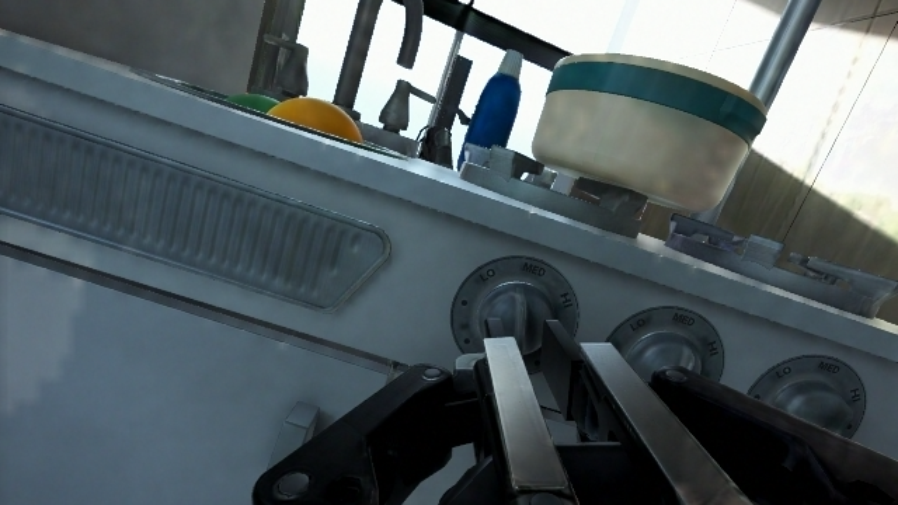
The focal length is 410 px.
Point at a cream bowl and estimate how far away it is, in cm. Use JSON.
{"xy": [643, 111], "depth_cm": 20.5}
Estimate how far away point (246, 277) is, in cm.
18.7
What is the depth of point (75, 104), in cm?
17.3
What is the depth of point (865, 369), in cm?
19.6
